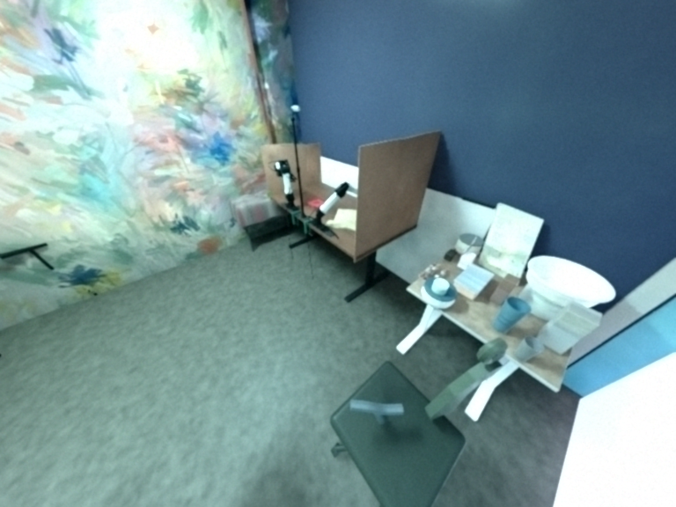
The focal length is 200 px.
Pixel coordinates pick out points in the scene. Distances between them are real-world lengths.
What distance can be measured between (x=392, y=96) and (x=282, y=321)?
2.205 metres

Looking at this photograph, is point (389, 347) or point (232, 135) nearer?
point (389, 347)

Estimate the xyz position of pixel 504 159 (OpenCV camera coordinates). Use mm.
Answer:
(1045, -588, 1280)

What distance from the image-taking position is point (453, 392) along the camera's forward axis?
811mm

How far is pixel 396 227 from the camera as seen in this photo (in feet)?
5.730

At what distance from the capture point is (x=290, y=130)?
2776 mm

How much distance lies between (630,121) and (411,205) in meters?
1.079

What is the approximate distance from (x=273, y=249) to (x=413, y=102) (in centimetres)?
229.5

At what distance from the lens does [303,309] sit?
208.9cm

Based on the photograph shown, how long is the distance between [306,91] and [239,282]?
2.416 m

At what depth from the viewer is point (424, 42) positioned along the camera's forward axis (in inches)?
53.72

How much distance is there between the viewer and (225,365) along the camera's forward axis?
166.1cm

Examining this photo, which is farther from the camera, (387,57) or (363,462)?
(387,57)

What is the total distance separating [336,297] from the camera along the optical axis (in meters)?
2.202

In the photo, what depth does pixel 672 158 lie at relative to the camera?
2.819 feet

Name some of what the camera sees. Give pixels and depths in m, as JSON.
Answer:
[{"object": "blue cup", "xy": [517, 305], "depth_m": 1.017}, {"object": "brown carton", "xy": [496, 295], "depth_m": 1.186}, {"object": "white box", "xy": [562, 332], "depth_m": 0.928}, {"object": "pale grey cup", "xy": [536, 346], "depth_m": 0.921}, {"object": "white basin", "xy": [562, 279], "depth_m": 1.166}]

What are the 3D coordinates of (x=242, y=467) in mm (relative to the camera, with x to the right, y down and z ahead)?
(-563, 1263, 1203)

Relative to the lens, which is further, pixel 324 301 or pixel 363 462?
pixel 324 301
